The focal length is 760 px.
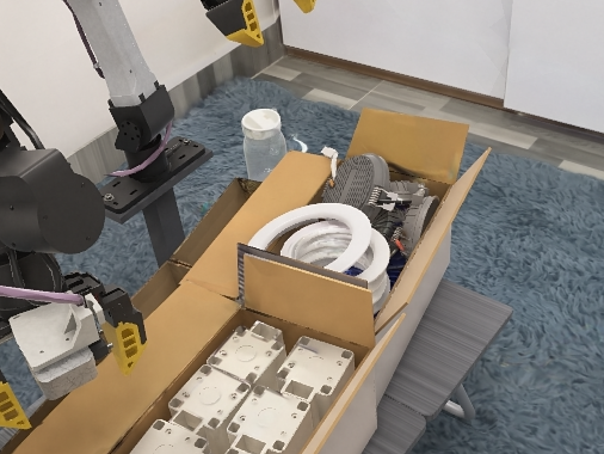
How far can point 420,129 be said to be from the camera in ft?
3.168

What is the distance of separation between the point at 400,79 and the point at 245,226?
1.103 m

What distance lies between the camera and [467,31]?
5.545 ft

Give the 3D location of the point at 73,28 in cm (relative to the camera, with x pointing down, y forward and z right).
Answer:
(-39.5, 152.4, -45.5)

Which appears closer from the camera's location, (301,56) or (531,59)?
(531,59)

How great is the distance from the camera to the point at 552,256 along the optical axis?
4.476 feet

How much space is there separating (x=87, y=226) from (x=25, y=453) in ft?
0.878

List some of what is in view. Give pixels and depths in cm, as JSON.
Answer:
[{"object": "grey ribbed lamp housing", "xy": [369, 170], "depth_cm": 90.5}, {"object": "white trim ring", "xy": [309, 214], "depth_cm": 88.7}]

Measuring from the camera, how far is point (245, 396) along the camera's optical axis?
73.9 cm

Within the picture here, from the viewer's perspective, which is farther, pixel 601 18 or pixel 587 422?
pixel 601 18

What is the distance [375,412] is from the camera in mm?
818

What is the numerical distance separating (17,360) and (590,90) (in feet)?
3.946

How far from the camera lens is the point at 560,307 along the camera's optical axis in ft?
4.156

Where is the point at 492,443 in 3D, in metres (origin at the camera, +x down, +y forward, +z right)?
(0.306, 1.080, 0.269)

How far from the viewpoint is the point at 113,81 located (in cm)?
110.7

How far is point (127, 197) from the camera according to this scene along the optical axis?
118.2cm

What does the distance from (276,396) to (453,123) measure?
418 millimetres

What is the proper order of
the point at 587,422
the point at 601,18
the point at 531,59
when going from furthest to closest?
the point at 531,59
the point at 601,18
the point at 587,422
